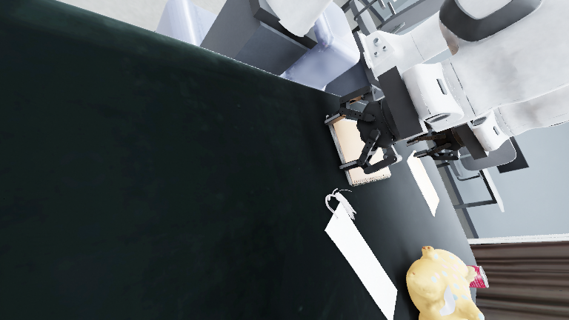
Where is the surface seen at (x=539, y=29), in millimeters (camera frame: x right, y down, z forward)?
(251, -129, 211)

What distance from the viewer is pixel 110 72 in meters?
0.198

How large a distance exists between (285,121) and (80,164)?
25.4cm

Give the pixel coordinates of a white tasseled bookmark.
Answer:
(375,281)

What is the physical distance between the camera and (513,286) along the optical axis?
87.4 centimetres

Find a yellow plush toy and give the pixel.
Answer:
[428,274]

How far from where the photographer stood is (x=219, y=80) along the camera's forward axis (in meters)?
0.285

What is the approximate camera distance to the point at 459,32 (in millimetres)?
264

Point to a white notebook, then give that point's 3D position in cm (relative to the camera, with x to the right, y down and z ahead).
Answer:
(427, 189), at (51.8, 10.6, 77.6)

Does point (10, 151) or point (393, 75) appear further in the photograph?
point (393, 75)

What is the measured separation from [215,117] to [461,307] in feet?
1.620

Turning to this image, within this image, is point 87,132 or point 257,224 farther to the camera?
point 257,224

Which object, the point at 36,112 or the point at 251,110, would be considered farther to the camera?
the point at 251,110

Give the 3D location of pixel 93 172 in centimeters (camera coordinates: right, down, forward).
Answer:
(-14.8, 1.0, 16.7)

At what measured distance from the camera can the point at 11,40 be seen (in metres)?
0.160

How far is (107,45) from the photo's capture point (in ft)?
0.669

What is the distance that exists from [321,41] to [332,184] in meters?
0.396

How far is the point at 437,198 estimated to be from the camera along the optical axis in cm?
81.0

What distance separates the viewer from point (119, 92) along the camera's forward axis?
19.8 cm

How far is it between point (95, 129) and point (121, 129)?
0.057 feet
